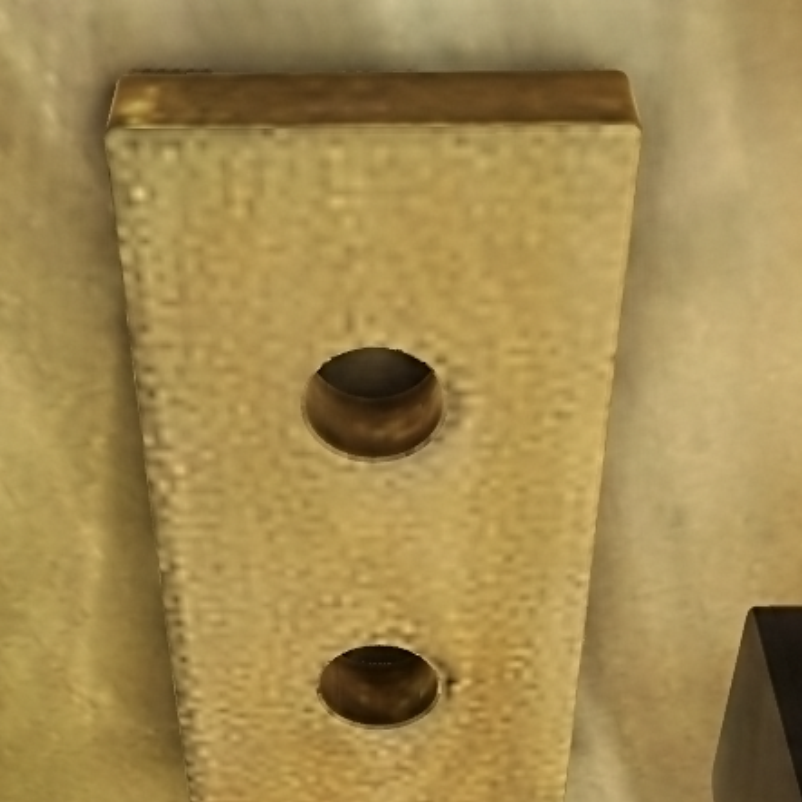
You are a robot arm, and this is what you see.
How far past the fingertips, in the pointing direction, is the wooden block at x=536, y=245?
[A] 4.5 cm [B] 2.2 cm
B
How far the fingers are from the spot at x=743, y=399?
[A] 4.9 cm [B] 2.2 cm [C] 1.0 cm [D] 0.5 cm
A
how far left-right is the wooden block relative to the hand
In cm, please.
1.5 cm right
